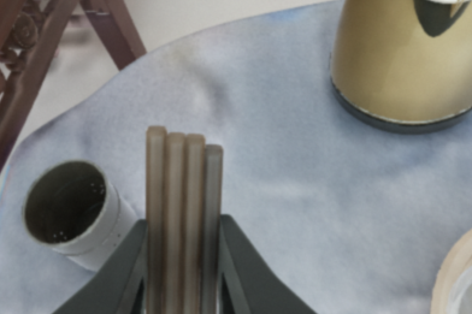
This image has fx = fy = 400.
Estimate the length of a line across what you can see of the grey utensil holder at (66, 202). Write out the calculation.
True size ≈ 7.4 cm
Opposite edges: (49, 246), (105, 175)
Apparent size = √((105 − 49)² + (246 − 175)²) = 90 px
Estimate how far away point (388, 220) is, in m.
0.384
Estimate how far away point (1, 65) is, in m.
1.575
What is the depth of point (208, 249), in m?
0.110
